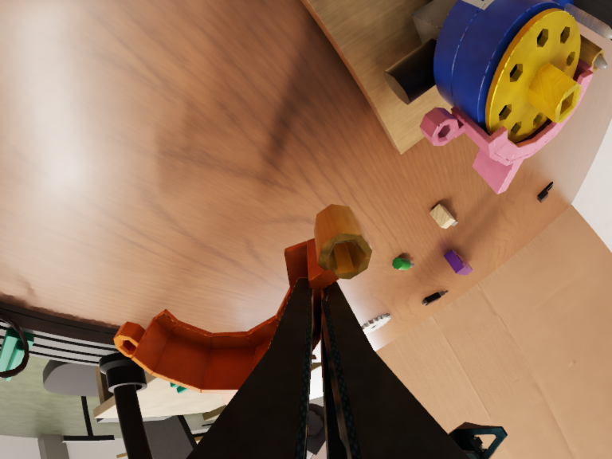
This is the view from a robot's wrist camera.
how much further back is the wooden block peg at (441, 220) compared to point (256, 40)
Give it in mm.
176 mm

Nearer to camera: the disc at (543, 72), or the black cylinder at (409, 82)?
the disc

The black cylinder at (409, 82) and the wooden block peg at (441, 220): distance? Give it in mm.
202 mm

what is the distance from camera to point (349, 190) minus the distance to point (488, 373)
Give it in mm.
-462 mm

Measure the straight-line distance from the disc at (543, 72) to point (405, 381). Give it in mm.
916 mm

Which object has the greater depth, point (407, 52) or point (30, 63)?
point (407, 52)

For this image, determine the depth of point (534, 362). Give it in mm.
630 mm

